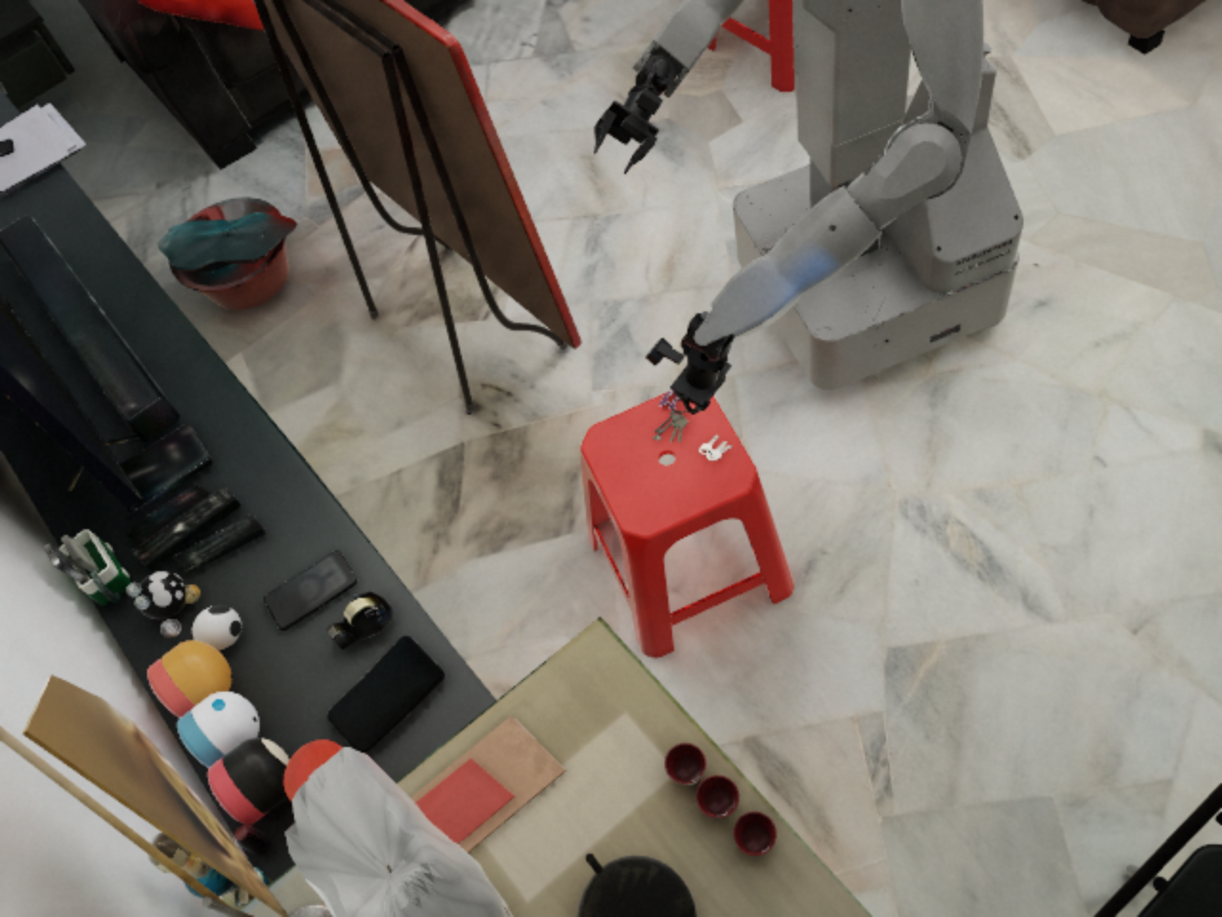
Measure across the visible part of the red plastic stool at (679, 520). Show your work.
Actual span: about 45.0 cm
Edges: (628, 408), (718, 603)
Span in pixels = sqrt((718 - 628)^2 + (603 - 408)^2) = 215 px
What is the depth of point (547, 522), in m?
2.674
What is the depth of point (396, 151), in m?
2.563
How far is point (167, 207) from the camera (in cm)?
341.4
